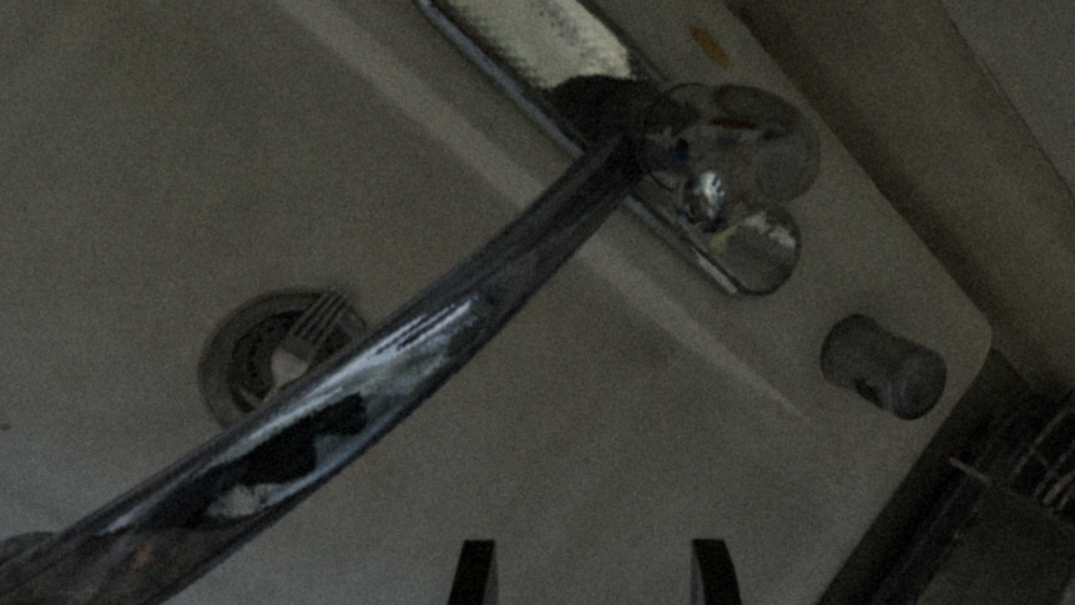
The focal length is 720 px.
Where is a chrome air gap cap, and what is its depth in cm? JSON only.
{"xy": [906, 388], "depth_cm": 38.0}
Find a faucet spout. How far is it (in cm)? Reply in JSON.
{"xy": [207, 503], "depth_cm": 16.1}
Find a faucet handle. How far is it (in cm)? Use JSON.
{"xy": [748, 152], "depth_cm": 17.1}
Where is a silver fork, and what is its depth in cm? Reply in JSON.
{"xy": [284, 362], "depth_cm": 50.3}
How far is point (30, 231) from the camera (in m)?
0.422
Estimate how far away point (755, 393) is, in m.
0.502
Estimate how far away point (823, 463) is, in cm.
45.4
